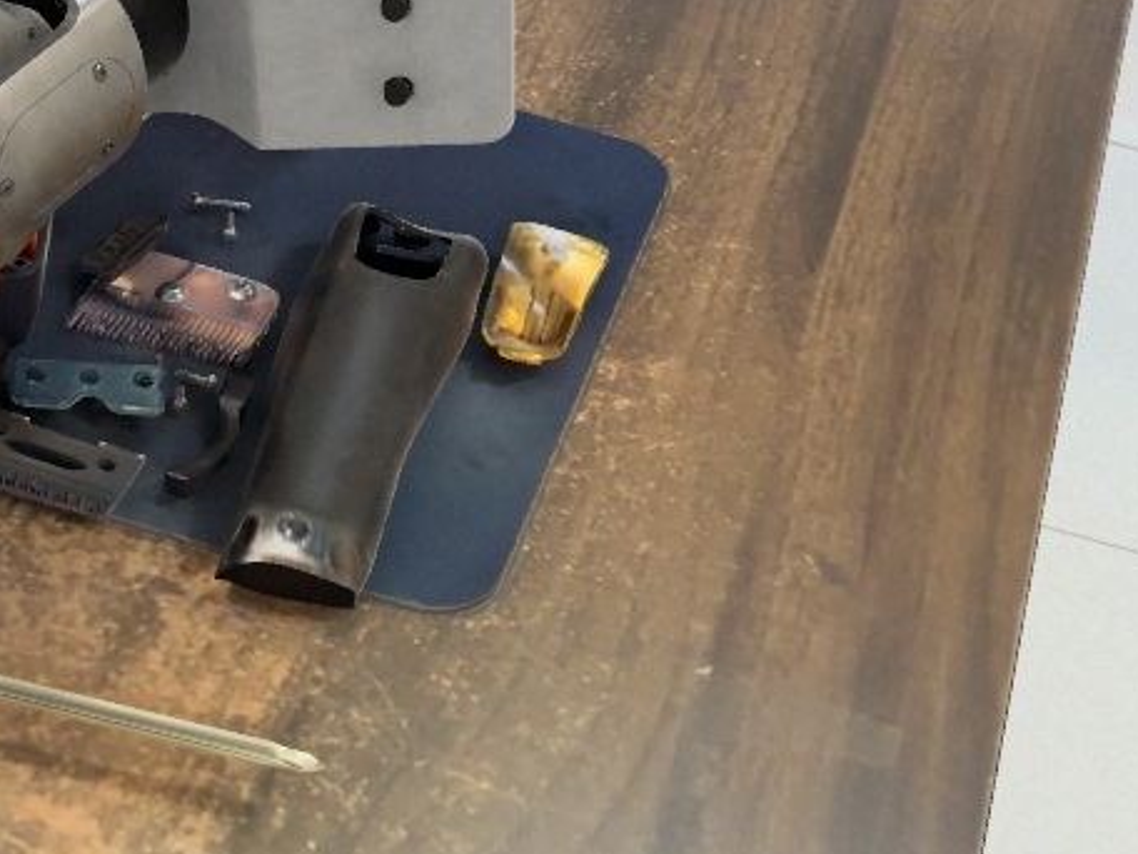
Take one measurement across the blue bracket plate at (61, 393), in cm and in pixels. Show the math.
Actual span ≈ 3.6 cm
Opposite edges: (10, 382), (164, 391)
Apparent span = sqrt((164 - 10)^2 + (391 - 382)^2) = 154 px
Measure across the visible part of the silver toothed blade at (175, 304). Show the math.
Actual span ≈ 4.7 cm
Opposite edges: (89, 284), (269, 326)
Apparent span = sqrt((269 - 89)^2 + (326 - 284)^2) = 185 px
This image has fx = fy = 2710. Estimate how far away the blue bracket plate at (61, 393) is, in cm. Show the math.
Distance from the camera = focal length * actual span / apparent span = 2710 * 3.6 / 154 = 63.4 cm
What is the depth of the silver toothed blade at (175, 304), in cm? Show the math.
Distance from the camera = focal length * actual span / apparent span = 2710 * 4.7 / 185 = 68.8 cm
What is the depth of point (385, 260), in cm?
71.0
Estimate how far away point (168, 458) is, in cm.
64.1
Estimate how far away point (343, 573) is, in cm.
60.3
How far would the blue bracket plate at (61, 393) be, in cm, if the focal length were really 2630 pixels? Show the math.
Distance from the camera = focal length * actual span / apparent span = 2630 * 3.6 / 154 = 61.5 cm
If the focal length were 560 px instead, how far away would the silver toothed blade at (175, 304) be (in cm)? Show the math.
Distance from the camera = focal length * actual span / apparent span = 560 * 4.7 / 185 = 14.2 cm
